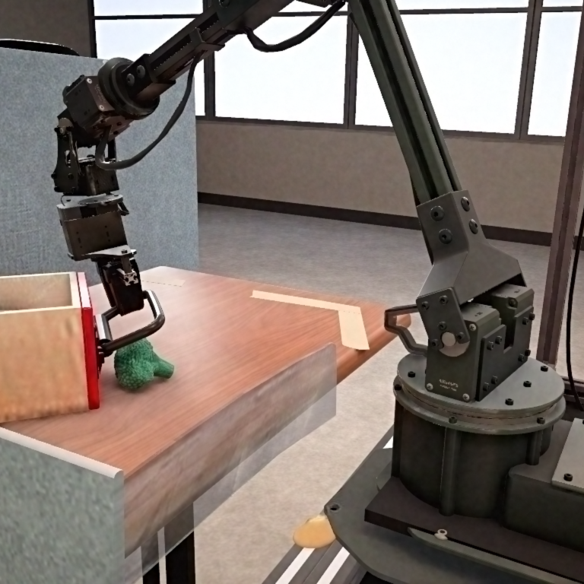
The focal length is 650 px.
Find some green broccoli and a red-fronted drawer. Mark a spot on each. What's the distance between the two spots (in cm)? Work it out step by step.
Green broccoli: at (144, 361), depth ≈ 55.0 cm
Red-fronted drawer: at (57, 352), depth ≈ 50.0 cm
Offset across the image ≈ 5.4 cm
Depth offset = 55.0 - 50.0 = 5.0 cm
Total distance = sqrt(offset across the image^2 + depth offset^2) = sqrt(5.4^2 + 5.0^2) = 7.4 cm
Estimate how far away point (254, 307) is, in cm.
80.4
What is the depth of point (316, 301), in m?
0.838
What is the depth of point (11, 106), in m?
0.725
